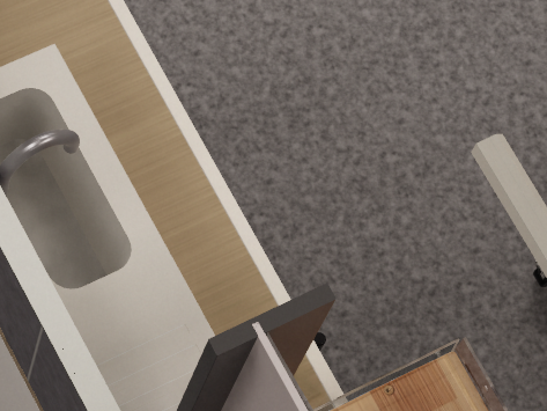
Assess if pixel (x=293, y=79) is at a larger distance from the camera than the white cabinet at (x=239, y=224). Yes.
What depth does the camera see pixel (x=9, y=132) at? Measure in metres. Roughly is fine. The depth is 2.3 meters.
Can you tell how far pixel (x=323, y=342) is from the camera? Measure in metres. Roughly is fine. Maybe 2.4 meters.
From the camera, how far is pixel (x=366, y=252)? Measure in metres. Roughly is fine. Around 2.9 meters.
